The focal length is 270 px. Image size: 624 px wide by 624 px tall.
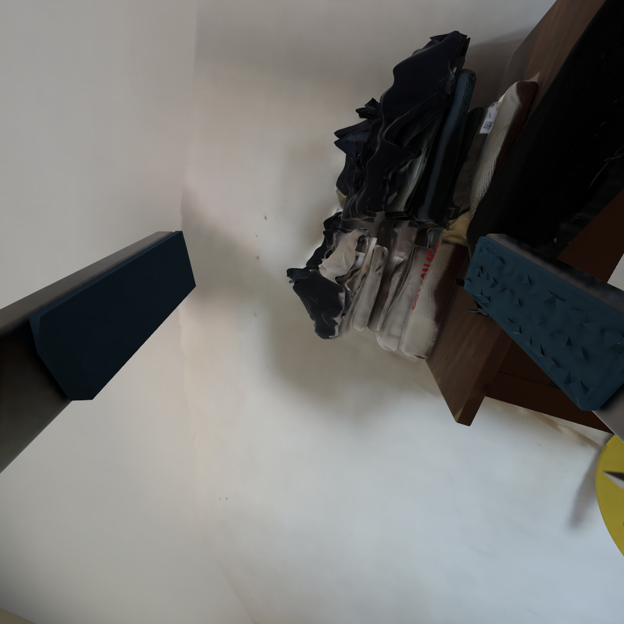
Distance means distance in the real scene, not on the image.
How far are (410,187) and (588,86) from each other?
0.25 m

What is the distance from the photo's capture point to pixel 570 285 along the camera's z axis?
0.182 ft

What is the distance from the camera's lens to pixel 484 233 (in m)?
0.39

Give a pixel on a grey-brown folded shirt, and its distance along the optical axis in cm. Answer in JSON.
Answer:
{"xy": [462, 191], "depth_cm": 46.2}

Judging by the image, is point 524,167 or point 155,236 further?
point 524,167

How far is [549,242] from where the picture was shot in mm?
257

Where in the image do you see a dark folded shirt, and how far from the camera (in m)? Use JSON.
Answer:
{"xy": [468, 133], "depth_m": 0.449}

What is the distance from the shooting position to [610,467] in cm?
66.3

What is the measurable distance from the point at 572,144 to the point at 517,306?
0.31m

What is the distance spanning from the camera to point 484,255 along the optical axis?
0.08 metres

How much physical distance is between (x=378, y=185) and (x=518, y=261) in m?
0.47

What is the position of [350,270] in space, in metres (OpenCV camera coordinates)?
(0.075, -0.081, 0.537)

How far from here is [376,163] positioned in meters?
0.48

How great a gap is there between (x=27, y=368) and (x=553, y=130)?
1.451ft

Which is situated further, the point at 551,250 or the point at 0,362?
the point at 551,250

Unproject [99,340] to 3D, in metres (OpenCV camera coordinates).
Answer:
(-0.044, 0.006, 0.057)

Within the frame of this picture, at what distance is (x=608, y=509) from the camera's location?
64.3 cm

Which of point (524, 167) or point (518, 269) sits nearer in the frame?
point (518, 269)

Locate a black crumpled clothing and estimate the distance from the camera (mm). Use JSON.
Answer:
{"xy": [369, 175], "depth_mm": 491}

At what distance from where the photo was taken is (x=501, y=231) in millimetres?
342
